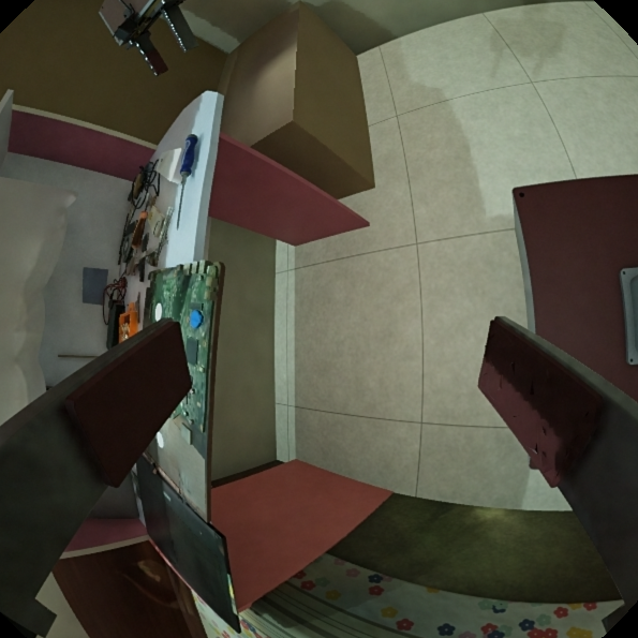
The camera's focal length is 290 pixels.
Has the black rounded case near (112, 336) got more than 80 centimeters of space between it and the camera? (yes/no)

no

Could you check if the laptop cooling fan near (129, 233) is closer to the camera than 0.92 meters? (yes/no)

yes

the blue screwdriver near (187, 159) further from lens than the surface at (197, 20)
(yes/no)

no

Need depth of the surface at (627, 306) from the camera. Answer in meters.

0.325 meters

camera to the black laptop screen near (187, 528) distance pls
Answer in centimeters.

36.7 centimeters

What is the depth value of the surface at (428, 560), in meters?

0.511 meters

